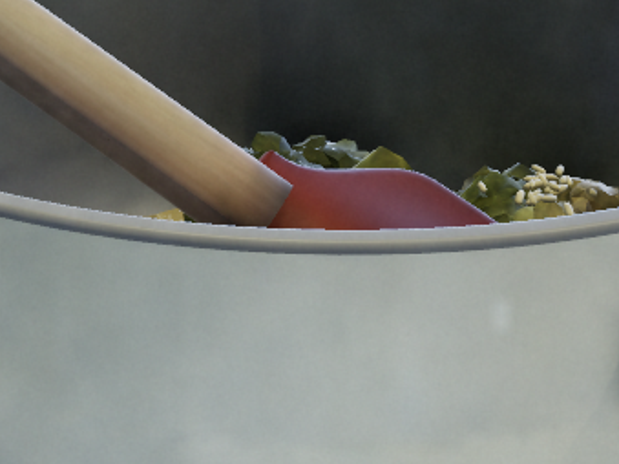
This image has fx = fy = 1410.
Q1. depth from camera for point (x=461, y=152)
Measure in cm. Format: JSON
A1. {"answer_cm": 35.3}

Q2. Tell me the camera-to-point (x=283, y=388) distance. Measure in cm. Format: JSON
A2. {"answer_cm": 15.9}

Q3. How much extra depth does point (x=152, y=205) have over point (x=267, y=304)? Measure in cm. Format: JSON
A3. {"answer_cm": 19.9}

